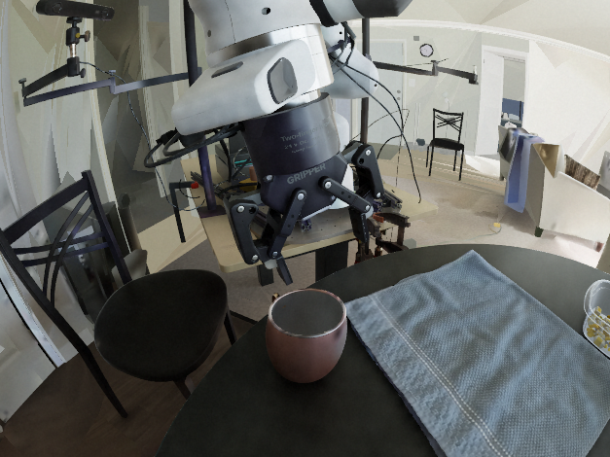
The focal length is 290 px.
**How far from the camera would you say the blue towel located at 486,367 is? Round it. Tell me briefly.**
Its depth is about 0.31 meters.

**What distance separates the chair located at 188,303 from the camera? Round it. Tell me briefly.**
About 0.88 meters.

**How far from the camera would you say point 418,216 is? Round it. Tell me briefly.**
Its depth is about 0.83 meters.

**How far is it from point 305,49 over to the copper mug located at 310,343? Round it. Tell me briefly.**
It comes to 0.26 meters.

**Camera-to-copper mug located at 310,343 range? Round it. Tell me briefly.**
Its depth is about 0.28 meters.

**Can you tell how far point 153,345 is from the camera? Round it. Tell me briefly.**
Looks like 0.71 meters.

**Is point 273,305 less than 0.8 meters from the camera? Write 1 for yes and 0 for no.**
1

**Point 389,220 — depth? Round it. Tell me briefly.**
0.74 meters or so.

